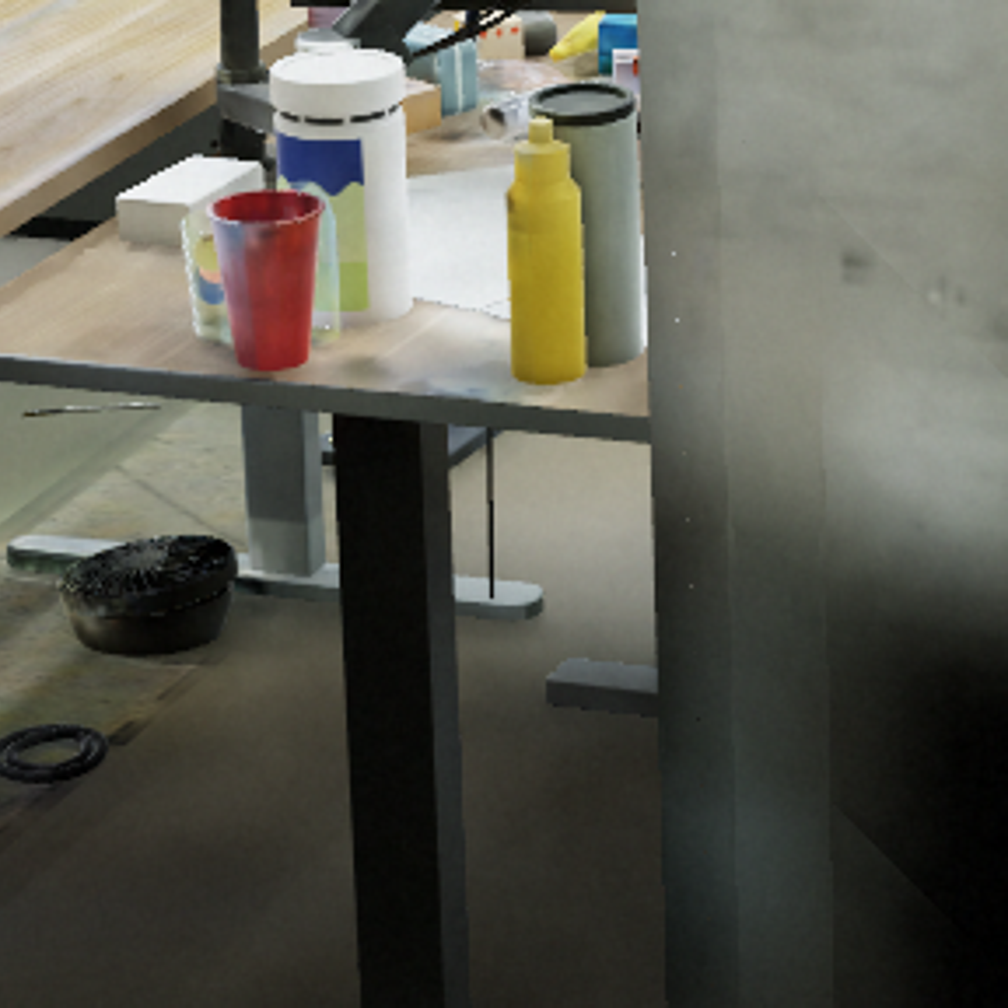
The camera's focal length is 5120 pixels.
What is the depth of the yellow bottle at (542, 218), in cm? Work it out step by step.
Physical size: about 21.4 cm
Edges: (539, 119), (549, 384)
Apparent size = sqrt((549 - 539)^2 + (384 - 119)^2) = 265 px
Distance from the camera = focal length * physical size / apparent size = 5120 * 21.4 / 265 = 413.5 cm
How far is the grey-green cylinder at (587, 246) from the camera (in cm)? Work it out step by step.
Physical size: about 23.0 cm
Edges: (581, 81), (593, 367)
Apparent size = sqrt((593 - 581)^2 + (367 - 81)^2) = 286 px
Distance from the camera = focal length * physical size / apparent size = 5120 * 23.0 / 286 = 411.7 cm
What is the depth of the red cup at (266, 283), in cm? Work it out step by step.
Physical size: about 15.2 cm
Edges: (266, 189), (266, 370)
Apparent size = 370 - 189 = 181 px
Distance from the camera = focal length * physical size / apparent size = 5120 * 15.2 / 181 = 430.0 cm
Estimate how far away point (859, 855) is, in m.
4.055
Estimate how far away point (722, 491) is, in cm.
399.9
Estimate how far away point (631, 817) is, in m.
5.291
